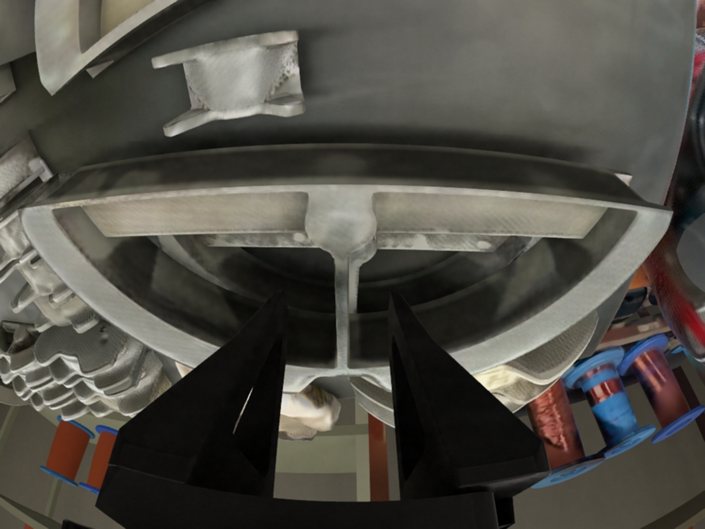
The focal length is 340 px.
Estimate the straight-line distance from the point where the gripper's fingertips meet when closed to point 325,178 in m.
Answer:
0.05

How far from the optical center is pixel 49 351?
0.658ft

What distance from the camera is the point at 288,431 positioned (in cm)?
29.3

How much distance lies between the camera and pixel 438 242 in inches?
6.61

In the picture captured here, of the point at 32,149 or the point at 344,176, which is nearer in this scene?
the point at 344,176

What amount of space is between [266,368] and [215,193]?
58 mm

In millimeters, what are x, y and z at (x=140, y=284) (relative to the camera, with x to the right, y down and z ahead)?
(-94, 9, 131)

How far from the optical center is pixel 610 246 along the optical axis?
10.9cm

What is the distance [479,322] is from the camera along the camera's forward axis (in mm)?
149

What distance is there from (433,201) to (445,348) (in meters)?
0.07

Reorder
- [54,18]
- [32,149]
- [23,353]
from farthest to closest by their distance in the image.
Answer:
[23,353] > [32,149] > [54,18]

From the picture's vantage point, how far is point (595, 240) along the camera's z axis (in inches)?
4.62

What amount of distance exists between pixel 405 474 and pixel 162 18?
0.597 feet

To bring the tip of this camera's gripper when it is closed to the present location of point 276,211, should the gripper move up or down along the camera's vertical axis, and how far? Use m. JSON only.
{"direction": "up", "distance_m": 0.032}

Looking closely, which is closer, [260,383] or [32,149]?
[260,383]

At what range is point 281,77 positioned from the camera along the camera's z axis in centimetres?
11.4

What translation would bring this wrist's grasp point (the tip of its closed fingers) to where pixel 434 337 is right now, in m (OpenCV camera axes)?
(0.044, 0.020, 0.034)

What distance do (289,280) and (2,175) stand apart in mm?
195

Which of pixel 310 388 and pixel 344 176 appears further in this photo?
pixel 310 388

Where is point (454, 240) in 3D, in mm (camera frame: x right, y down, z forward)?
(51, -12, 167)

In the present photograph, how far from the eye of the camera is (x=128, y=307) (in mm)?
127

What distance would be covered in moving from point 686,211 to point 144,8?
0.35 m

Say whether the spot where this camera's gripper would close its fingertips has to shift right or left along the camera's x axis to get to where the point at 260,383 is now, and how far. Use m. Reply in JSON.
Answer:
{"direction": "left", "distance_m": 0.025}

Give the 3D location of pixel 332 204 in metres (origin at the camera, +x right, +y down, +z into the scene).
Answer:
(-0.006, -0.017, 0.098)

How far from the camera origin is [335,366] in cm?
15.3

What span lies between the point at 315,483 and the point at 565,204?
1636 mm

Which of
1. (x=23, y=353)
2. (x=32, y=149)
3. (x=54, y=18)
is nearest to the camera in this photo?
(x=54, y=18)
